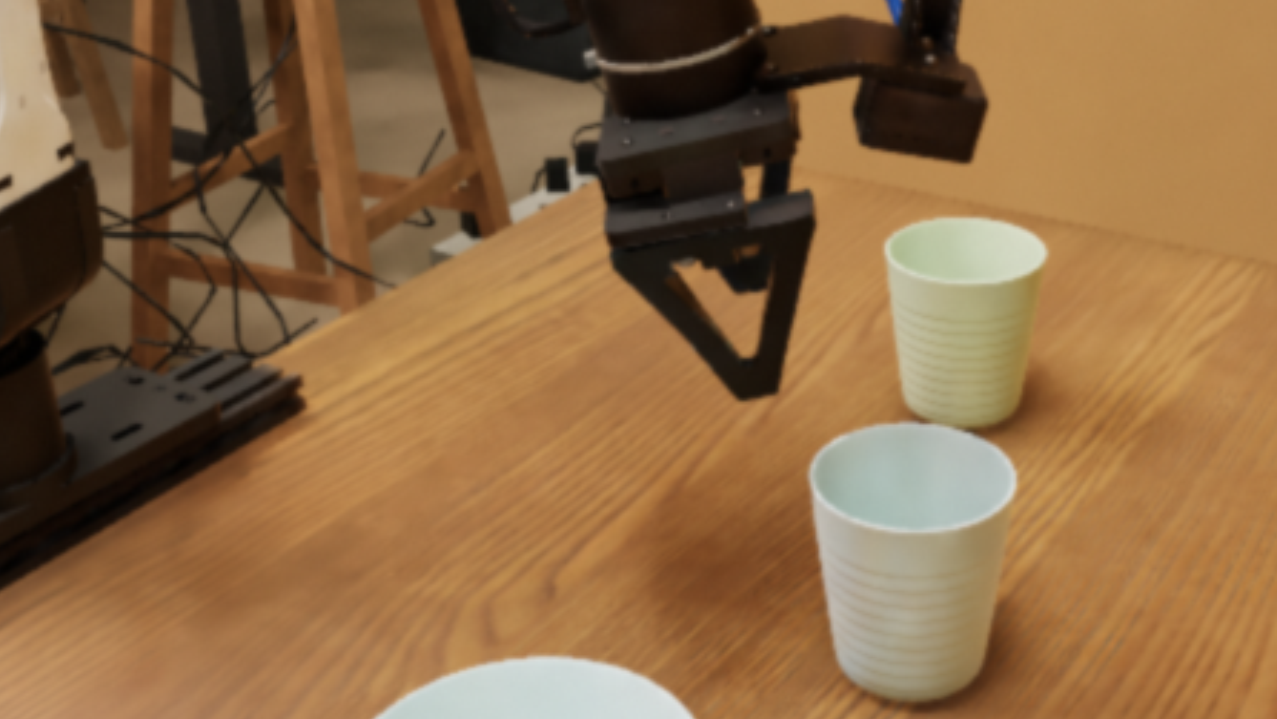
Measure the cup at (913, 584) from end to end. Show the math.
Real size ~ 10.4 cm
Edge pixels: (913, 423), (913, 701)
Size in pixels = 701 - 423 = 278 px
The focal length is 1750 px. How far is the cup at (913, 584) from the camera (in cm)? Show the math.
Distance from the camera = focal length * real size / size in pixels = 1750 * 10.4 / 278 = 65.5 cm
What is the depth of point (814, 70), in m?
0.577
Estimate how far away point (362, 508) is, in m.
0.787
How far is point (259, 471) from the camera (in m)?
0.818
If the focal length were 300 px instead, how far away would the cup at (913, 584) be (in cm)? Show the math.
Distance from the camera = focal length * real size / size in pixels = 300 * 10.4 / 278 = 11.2 cm
